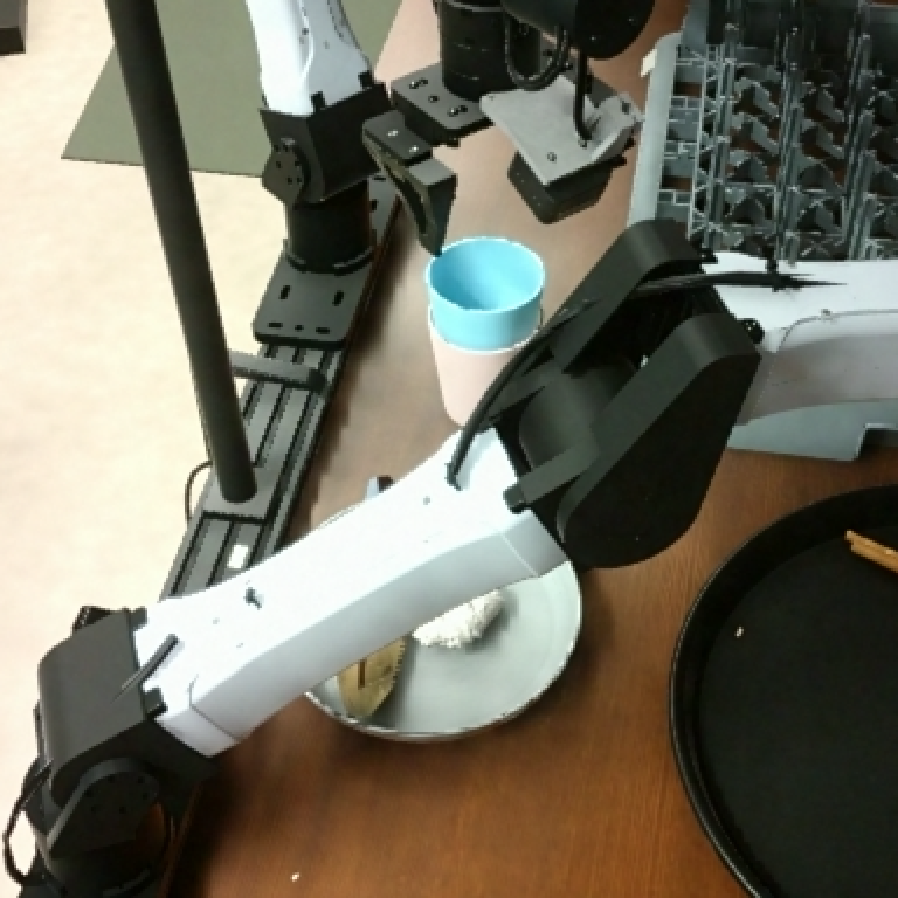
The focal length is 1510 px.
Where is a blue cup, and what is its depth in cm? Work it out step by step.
Pixel: (492, 288)
Edges: (430, 294), (542, 294)
Span in the image = 542 - 430 = 112 px
Real span ≈ 7.0 cm
Depth = focal length × real span / span in the image = 1510 × 7.0 / 112 = 94.4 cm
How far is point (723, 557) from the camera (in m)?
0.956
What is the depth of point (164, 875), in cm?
77.4
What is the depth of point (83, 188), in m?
2.477
